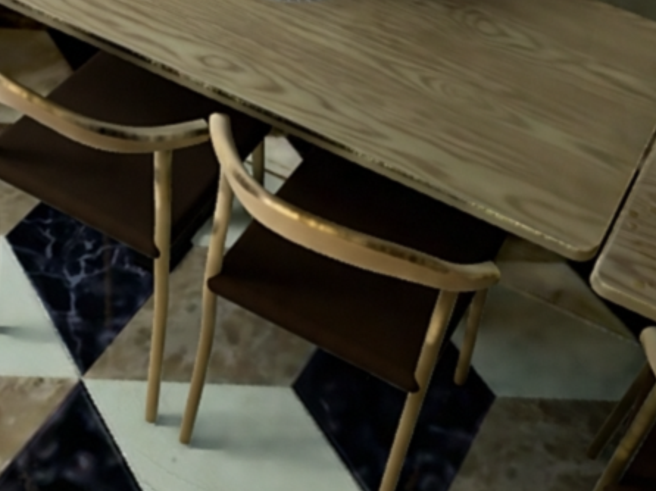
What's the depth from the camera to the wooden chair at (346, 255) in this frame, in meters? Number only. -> 1.56
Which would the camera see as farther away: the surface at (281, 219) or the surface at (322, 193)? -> surface at (322, 193)
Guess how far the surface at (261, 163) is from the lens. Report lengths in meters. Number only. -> 2.16
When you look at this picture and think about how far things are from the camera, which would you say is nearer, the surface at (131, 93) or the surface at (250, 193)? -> surface at (250, 193)
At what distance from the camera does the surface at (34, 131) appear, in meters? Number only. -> 2.00
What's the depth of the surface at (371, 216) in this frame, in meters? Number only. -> 1.98
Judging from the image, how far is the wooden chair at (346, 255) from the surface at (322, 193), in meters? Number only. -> 0.45
